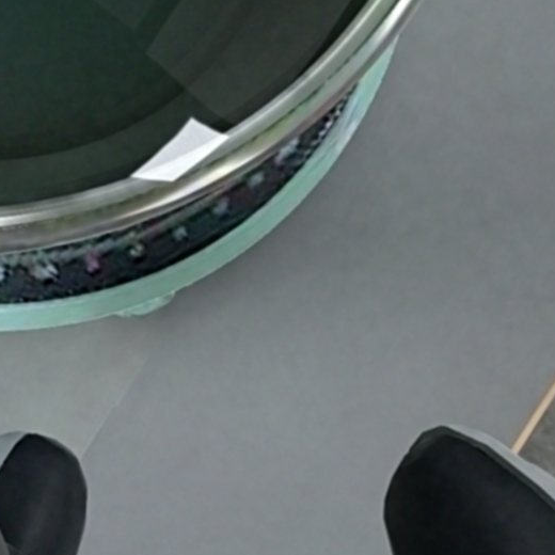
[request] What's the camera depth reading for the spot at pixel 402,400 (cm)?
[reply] Its depth is about 32.4 cm.
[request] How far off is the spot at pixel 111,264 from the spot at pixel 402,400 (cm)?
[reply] 20.3 cm or so.
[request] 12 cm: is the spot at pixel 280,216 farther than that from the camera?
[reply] yes
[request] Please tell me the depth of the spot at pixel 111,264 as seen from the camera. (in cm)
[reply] About 17.5 cm.
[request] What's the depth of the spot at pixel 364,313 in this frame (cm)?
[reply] The camera is 30.1 cm from the spot at pixel 364,313.
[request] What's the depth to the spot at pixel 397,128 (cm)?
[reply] The camera is 28.1 cm from the spot at pixel 397,128.
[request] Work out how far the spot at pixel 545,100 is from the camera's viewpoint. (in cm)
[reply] It's 31.0 cm away.
